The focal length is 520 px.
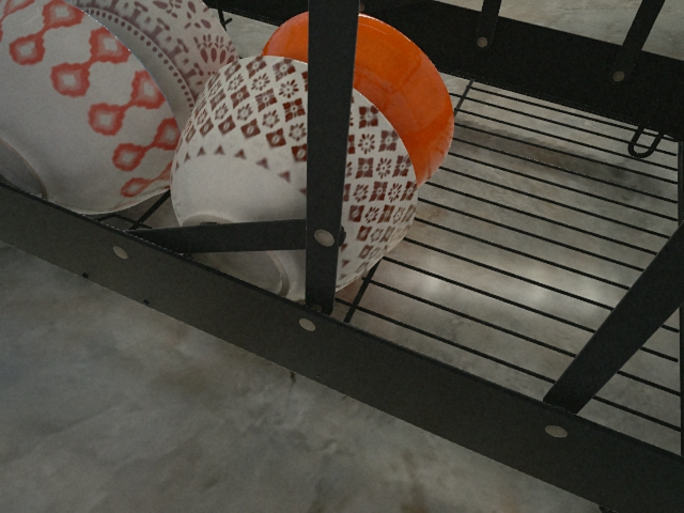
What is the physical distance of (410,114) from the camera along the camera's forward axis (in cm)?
24.0

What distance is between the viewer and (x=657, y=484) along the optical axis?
0.573 ft

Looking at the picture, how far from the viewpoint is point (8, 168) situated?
0.824 feet

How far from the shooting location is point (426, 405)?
7.89 inches

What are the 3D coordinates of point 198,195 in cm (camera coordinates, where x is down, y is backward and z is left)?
(-2.4, -20.1, 5.6)

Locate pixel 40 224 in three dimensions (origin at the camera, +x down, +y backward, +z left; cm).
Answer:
(-1.4, -23.6, 13.7)

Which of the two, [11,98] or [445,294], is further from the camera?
[445,294]

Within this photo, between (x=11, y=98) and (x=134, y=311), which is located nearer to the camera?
(x=11, y=98)

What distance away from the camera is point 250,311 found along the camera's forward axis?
0.683 feet

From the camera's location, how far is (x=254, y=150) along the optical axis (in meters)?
0.19

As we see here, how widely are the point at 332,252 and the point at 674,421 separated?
0.19m

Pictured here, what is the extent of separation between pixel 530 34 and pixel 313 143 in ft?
0.94

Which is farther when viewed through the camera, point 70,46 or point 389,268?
point 389,268

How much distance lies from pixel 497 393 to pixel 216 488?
0.399 feet

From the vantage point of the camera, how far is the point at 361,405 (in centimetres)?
24.2

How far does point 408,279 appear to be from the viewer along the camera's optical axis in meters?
0.29

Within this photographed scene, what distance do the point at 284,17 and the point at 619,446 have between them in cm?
39.7
